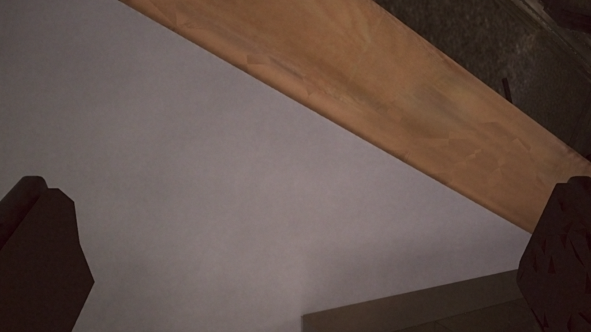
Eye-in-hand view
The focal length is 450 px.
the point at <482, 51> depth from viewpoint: 1120 mm
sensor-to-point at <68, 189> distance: 232 mm
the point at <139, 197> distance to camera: 248 mm
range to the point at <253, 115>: 271 mm
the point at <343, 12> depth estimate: 311 mm
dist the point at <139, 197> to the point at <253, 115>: 81 mm
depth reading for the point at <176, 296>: 261 mm
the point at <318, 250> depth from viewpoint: 298 mm
